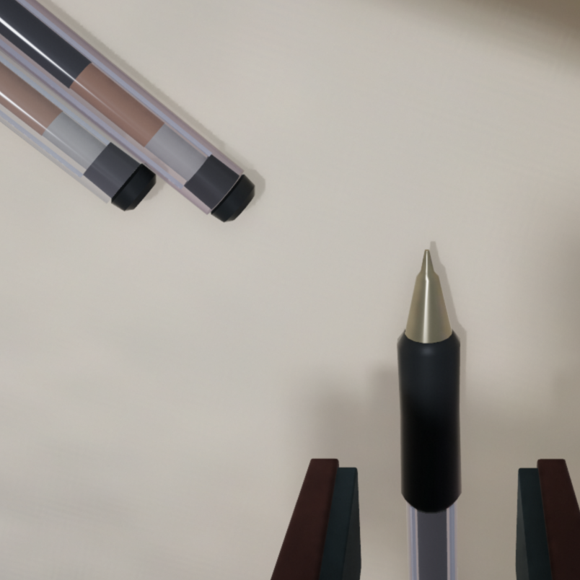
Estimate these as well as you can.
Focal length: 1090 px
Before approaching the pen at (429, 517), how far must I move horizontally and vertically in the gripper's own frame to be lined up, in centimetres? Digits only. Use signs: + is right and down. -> -0.2, 2.1
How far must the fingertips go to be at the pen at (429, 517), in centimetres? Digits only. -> 3.7
